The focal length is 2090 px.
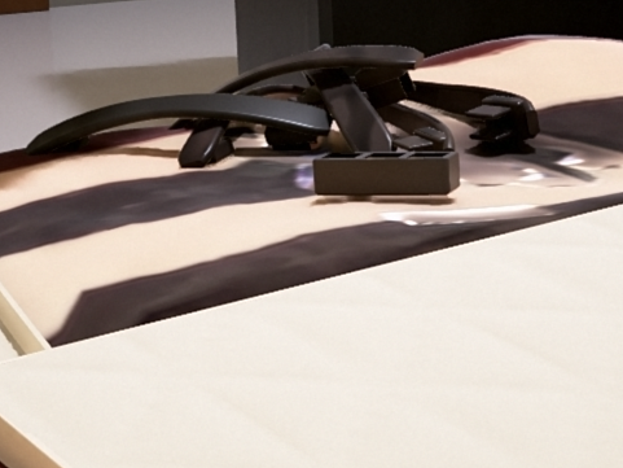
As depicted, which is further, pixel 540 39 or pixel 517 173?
pixel 540 39

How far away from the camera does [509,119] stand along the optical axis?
0.726 meters

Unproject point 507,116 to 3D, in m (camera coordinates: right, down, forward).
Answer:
(0.068, -0.041, 0.726)

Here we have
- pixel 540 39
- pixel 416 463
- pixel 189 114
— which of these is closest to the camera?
pixel 416 463

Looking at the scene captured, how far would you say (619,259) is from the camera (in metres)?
0.535

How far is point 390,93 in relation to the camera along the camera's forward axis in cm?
74.0

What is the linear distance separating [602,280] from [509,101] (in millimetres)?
211

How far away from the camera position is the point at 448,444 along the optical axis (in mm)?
432

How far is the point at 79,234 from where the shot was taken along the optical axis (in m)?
0.643

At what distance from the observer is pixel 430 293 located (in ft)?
1.713

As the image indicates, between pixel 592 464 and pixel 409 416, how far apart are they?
4.5 centimetres

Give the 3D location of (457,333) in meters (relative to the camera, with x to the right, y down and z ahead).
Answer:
(0.034, 0.023, 0.493)

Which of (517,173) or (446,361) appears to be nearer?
(446,361)

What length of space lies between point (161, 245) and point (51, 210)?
0.082m

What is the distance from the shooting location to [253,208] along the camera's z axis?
65.3 centimetres

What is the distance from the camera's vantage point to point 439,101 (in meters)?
0.772

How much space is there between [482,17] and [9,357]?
60.88 inches
